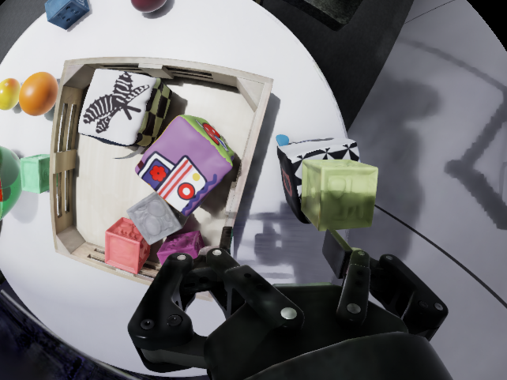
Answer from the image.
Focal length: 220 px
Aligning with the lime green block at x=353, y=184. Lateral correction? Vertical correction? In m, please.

The move is 0.063 m right and 0.041 m up.

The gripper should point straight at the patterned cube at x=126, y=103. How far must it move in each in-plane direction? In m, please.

You'd go 0.145 m left and 0.116 m up.

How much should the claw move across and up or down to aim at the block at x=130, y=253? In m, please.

Shift it 0.178 m left and 0.069 m down.

